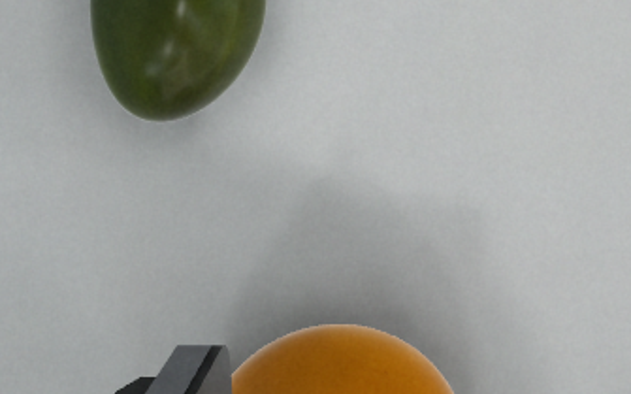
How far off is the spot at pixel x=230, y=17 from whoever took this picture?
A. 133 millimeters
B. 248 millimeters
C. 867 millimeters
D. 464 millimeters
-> B. 248 millimeters
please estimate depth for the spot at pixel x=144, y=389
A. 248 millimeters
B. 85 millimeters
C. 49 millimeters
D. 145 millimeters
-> D. 145 millimeters
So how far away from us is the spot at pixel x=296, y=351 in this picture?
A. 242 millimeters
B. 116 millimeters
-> A. 242 millimeters
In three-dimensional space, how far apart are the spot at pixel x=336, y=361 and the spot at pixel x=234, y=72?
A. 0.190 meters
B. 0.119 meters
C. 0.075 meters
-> C. 0.075 meters
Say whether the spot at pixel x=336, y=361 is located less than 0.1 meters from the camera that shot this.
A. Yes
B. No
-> B. No
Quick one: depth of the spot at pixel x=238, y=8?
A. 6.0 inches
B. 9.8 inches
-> B. 9.8 inches
